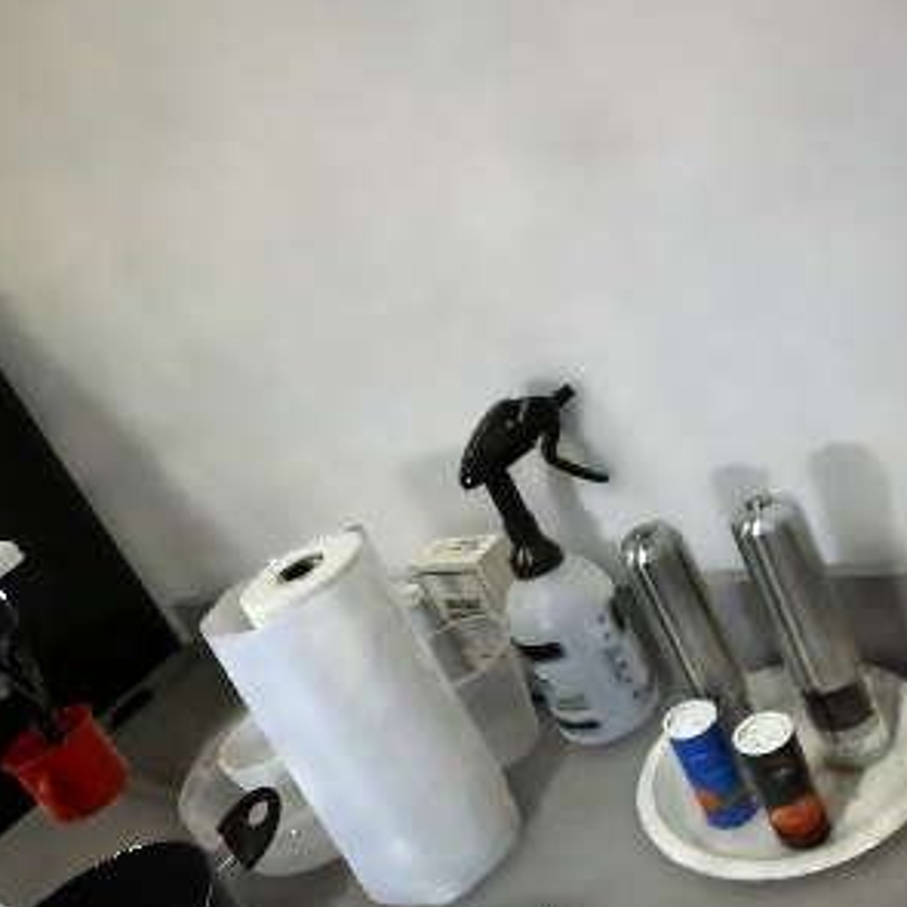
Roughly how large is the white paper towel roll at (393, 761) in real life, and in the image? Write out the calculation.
Real size ≈ 30.4 cm
Endpoints: (270, 562), (472, 888)
Apparent size = √((472 - 270)² + (888 - 562)²) = 384 px
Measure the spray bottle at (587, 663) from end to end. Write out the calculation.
Real size ≈ 16.1 cm
Endpoints: (543, 575), (623, 734)
Apparent size = √((623 - 543)² + (734 - 575)²) = 178 px
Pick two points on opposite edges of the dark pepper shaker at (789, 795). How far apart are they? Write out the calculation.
Real size ≈ 9.8 cm
Endpoints: (755, 713), (812, 848)
Apparent size = √((812 - 755)² + (848 - 713)²) = 147 px
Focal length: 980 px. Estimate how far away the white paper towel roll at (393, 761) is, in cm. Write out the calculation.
Depth = focal length × real size / apparent size = 980 × 30.4 / 384 = 77.6 cm
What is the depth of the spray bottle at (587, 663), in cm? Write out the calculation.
Depth = focal length × real size / apparent size = 980 × 16.1 / 178 = 88.6 cm
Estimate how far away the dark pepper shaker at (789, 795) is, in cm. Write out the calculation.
Depth = focal length × real size / apparent size = 980 × 9.8 / 147 = 65.3 cm
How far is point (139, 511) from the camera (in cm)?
138.7
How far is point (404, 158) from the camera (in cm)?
78.9
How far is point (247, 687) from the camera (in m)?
0.724
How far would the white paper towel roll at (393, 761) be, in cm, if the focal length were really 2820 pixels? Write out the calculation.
Depth = focal length × real size / apparent size = 2820 × 30.4 / 384 = 223.2 cm
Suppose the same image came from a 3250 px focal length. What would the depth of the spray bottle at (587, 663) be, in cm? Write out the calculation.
Depth = focal length × real size / apparent size = 3250 × 16.1 / 178 = 294.0 cm
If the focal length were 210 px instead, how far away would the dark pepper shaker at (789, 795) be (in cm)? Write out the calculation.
Depth = focal length × real size / apparent size = 210 × 9.8 / 147 = 14.0 cm
